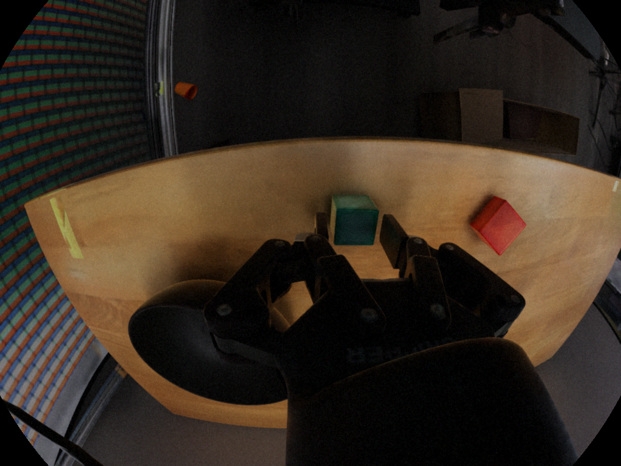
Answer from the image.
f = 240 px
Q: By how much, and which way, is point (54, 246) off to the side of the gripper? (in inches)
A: Roughly 15.0 inches left.
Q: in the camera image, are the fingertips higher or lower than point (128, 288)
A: The fingertips are higher in the camera image.
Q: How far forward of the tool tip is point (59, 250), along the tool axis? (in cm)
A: Estimated 1.6 centimetres.
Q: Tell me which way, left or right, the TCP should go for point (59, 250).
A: I'd say left.
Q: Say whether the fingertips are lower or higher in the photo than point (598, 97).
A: The fingertips are lower in the photo.
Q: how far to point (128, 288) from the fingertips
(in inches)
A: About 10.3 inches.
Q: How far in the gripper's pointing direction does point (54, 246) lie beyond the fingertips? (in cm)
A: Point (54, 246) is 1.6 centimetres ahead.
